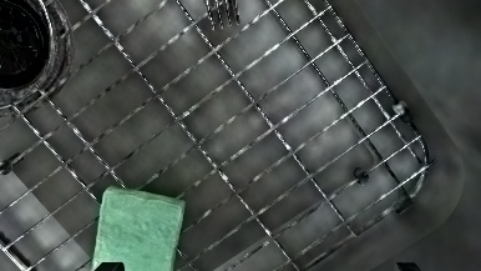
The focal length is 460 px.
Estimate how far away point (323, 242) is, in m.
0.43
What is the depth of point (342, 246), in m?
0.41
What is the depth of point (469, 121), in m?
0.30
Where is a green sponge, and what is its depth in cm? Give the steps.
Position in the image: (132, 239)
Edge pixels: (96, 242), (175, 258)
Span in pixels = √((175 - 96)² + (258 - 242)²) = 81 px
Real span ≈ 6.8 cm
Distance = focal length × real span / span in pixels = 460 × 6.8 / 81 = 38.6 cm
